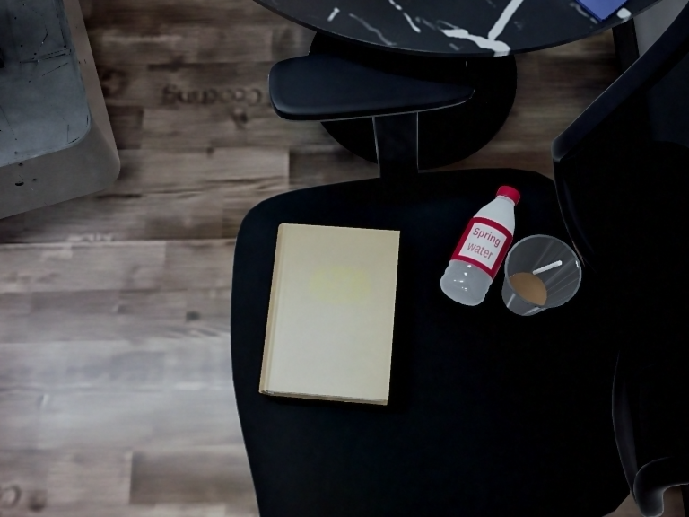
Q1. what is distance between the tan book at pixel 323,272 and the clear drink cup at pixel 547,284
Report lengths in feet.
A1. About 1.0 feet

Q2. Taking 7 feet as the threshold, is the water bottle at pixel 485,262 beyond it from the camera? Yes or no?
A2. No

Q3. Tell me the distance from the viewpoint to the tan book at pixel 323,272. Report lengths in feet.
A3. About 3.4 feet

